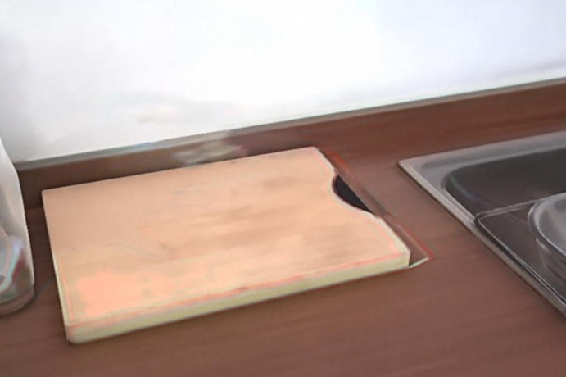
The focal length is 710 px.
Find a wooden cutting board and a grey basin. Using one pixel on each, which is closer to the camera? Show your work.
Wooden cutting board: at (139, 261), depth ≈ 69.3 cm
Grey basin: at (544, 211), depth ≈ 82.1 cm
Depths: 69.3 < 82.1
Answer: wooden cutting board
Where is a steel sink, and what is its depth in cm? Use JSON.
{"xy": [504, 162], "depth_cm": 92.8}
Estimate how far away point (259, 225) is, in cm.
74.8
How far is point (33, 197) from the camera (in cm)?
80.9
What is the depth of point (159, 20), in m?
0.782
